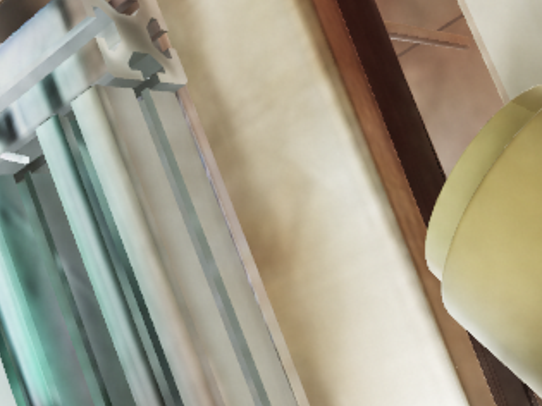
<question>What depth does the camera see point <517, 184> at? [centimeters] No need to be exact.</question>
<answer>13 cm</answer>
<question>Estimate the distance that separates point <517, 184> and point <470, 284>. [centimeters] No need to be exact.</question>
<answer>2 cm</answer>
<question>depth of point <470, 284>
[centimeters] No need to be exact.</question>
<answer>14 cm</answer>
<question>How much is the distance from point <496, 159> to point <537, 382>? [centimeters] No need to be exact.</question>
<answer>4 cm</answer>
